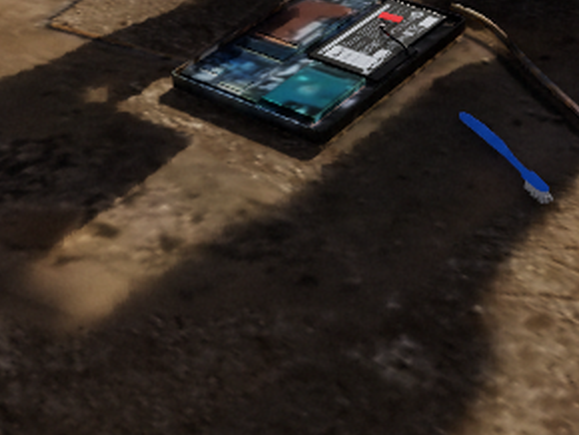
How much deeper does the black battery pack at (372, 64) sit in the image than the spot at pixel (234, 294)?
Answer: Just about 0.9 feet.
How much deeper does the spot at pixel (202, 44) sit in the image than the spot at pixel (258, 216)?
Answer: Just about 0.9 feet.
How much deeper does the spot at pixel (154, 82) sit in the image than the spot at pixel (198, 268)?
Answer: Just about 0.8 feet.
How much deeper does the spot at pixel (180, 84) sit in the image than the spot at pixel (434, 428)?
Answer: Just about 1.3 feet.
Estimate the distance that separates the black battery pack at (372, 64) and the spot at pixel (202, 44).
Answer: 0.7 feet or so.
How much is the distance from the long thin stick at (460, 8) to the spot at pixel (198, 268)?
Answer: 1.8 feet or so.
